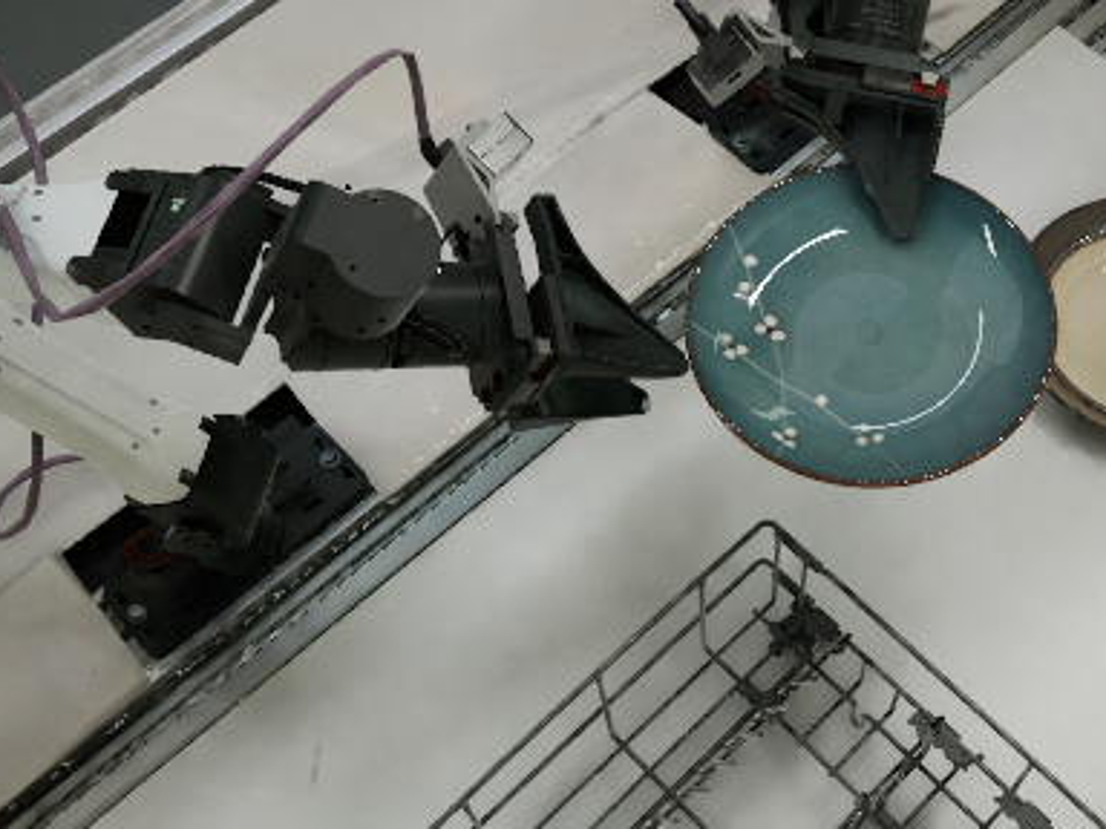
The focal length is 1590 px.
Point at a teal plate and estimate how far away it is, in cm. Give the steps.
Position in the image: (888, 404)
Edge pixels: (685, 310), (1056, 346)
Size in pixels = sqrt((1056 - 685)^2 + (346 - 310)^2) = 373 px
Actual size: about 21.3 cm
Depth = focal length * actual size / size in pixels = 1590 * 21.3 / 373 = 90.8 cm
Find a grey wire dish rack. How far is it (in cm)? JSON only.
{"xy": [807, 620], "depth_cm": 107.2}
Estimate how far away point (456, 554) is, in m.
1.190
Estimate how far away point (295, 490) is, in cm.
117.9
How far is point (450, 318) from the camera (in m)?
0.826
